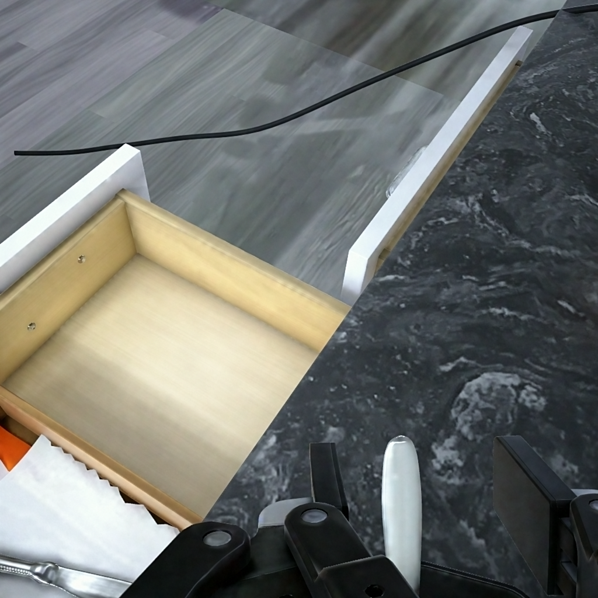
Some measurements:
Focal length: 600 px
[INFO] estimated depth of the point at <517, 198> (meters): 0.496
[INFO] estimated depth of the utensil at <408, 520> (meters): 0.214
[INFO] estimated depth of the point at <349, 208> (meters): 1.679
[INFO] estimated depth of the point at <555, 119> (meters): 0.560
[INFO] estimated depth of the point at <142, 553> (meters): 0.449
[INFO] estimated depth of the point at <132, 513> (meters): 0.461
[INFO] dist the point at <47, 218> to the utensil at <408, 520> (meters): 0.426
